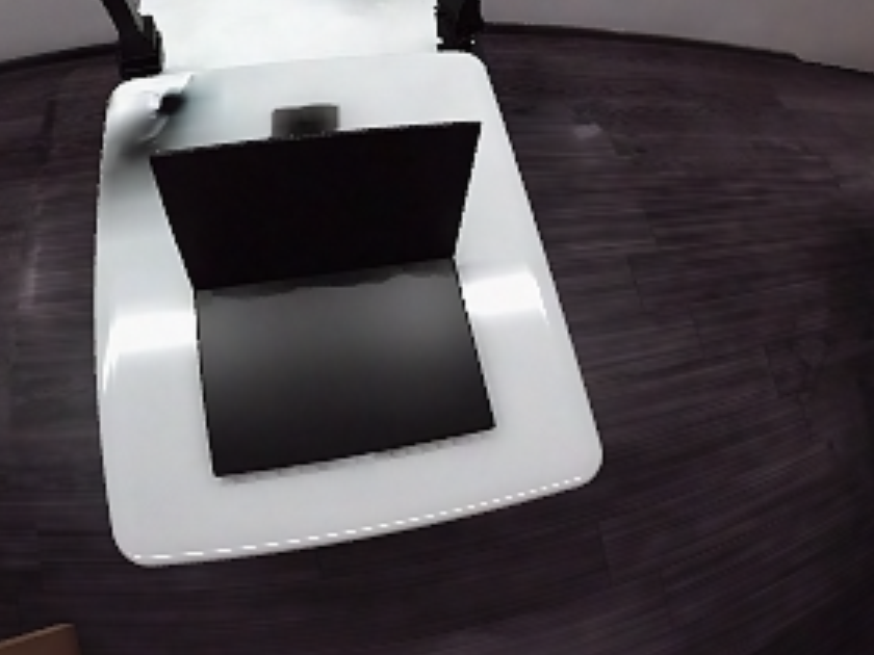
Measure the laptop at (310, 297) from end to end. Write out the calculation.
Actual size: about 37.9 cm
Edges: (193, 314), (458, 276)
Apparent size = sqrt((458 - 193)^2 + (314 - 276)^2) = 268 px
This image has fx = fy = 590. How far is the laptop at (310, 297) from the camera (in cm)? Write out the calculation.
Distance = focal length * actual size / apparent size = 590 * 37.9 / 268 = 83.4 cm
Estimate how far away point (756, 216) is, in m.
2.073
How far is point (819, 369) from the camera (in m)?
1.842
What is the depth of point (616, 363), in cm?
168.2
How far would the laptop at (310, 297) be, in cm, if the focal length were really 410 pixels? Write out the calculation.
Distance = focal length * actual size / apparent size = 410 * 37.9 / 268 = 58.0 cm
